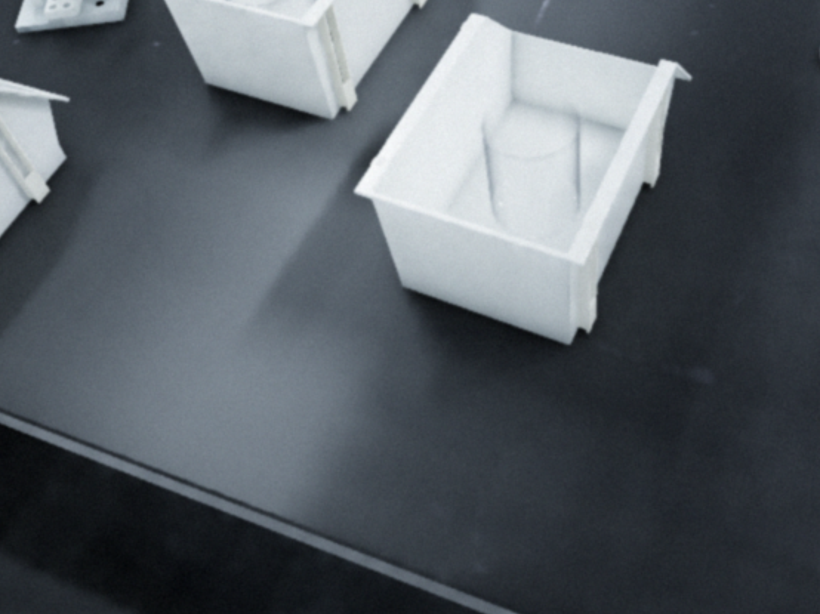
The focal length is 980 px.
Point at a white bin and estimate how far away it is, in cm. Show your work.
Pixel: (429, 156)
Edges: (398, 125), (631, 207)
Span in pixels = sqrt((631 - 398)**2 + (207 - 125)**2) = 247 px
Real span ~ 17.6 cm
Distance from the camera = focal length * real span / span in pixels = 980 * 17.6 / 247 = 69.8 cm
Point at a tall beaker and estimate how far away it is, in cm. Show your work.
Pixel: (538, 144)
Edges: (530, 79), (530, 239)
Span in pixels = 239 - 79 = 160 px
Real span ~ 11.3 cm
Distance from the camera = focal length * real span / span in pixels = 980 * 11.3 / 160 = 69.2 cm
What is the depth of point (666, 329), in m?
0.653
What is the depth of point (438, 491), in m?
0.598
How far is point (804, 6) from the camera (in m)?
0.834
